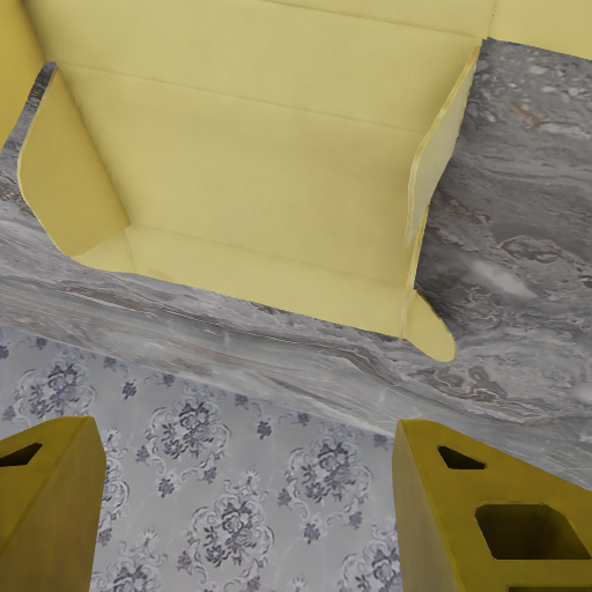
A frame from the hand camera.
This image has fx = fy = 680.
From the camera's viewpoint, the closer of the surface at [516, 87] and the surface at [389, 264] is the surface at [516, 87].
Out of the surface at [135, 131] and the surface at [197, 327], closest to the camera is the surface at [135, 131].
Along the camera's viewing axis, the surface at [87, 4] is 213mm out.
